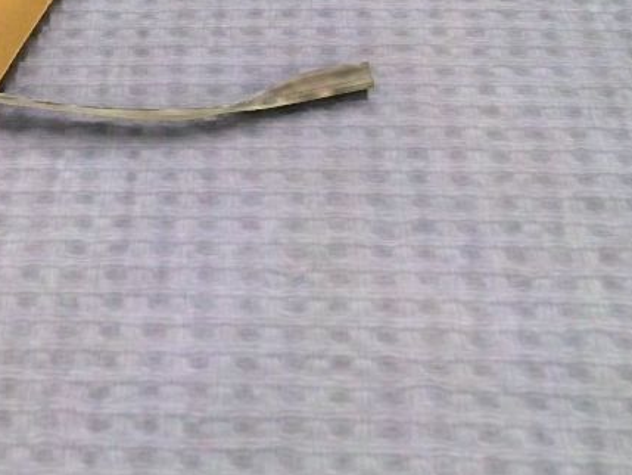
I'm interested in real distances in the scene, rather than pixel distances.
the point at (236,36) ↔ the point at (436,456) distance	13.9cm.
the point at (564,410) ↔ the point at (576,201) distance	6.0cm.
the point at (532,158) ↔ the point at (13,376) distance	15.1cm.
the point at (436,456)-to-point at (576,201) depth gap	4.1cm.
distance camera to the point at (13,376)	19.2cm.
the point at (564,410) camera depth	20.3cm.
